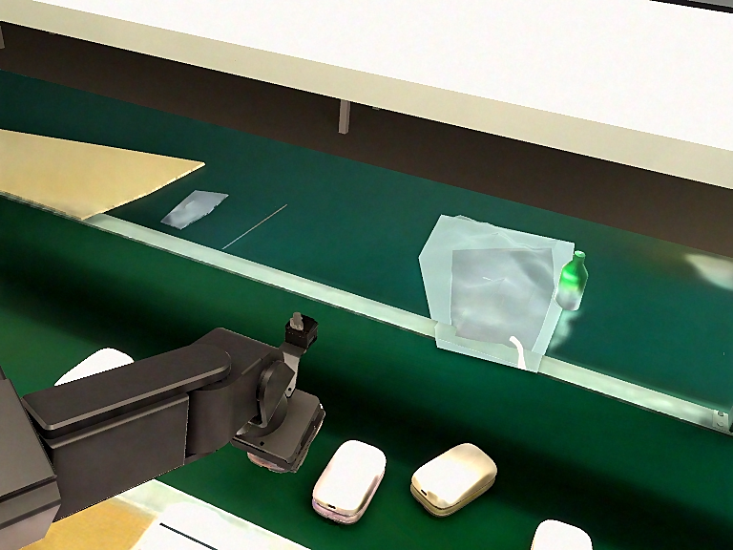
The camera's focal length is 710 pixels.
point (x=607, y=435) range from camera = 35 inches
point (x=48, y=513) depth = 17 inches
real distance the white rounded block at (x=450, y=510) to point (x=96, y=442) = 16 inches
